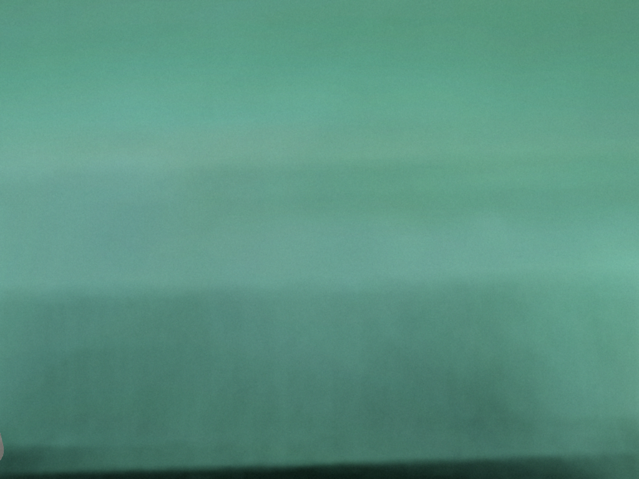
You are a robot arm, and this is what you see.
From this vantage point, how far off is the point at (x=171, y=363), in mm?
111mm
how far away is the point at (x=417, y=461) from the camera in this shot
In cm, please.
10.4cm
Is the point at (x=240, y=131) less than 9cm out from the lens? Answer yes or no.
no
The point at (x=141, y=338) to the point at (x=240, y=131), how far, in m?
0.045m
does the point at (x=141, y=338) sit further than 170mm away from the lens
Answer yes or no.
no
